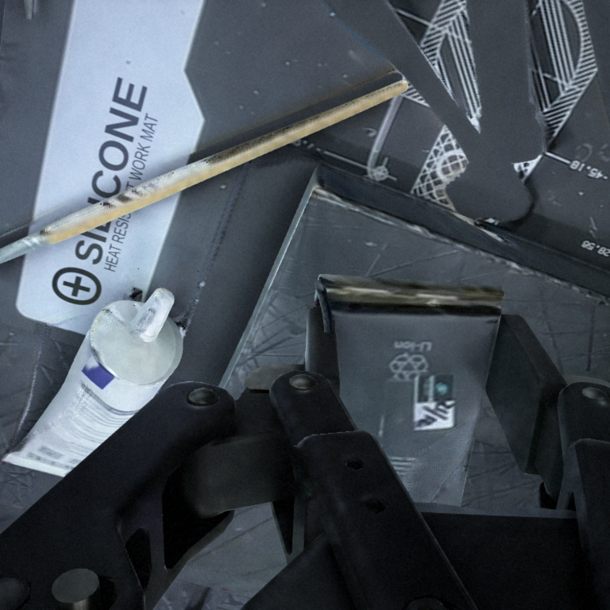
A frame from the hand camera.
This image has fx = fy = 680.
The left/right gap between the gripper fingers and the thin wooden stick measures 7.5 cm to the left.
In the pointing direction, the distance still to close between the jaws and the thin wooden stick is 8.7 cm.
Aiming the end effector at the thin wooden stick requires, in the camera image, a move up.
